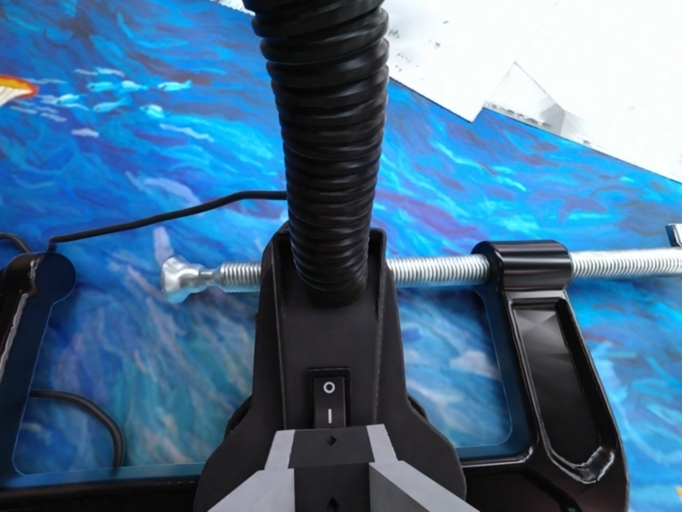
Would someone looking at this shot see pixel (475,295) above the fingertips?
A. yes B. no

A

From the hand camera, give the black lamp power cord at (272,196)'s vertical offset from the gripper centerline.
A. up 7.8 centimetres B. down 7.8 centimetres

A

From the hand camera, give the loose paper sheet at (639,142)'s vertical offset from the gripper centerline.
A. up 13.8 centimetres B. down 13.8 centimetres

A

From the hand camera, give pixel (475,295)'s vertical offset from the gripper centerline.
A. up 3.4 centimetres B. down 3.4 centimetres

A

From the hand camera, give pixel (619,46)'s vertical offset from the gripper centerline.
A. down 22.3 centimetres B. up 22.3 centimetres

B

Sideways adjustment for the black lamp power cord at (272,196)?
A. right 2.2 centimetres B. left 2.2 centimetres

B

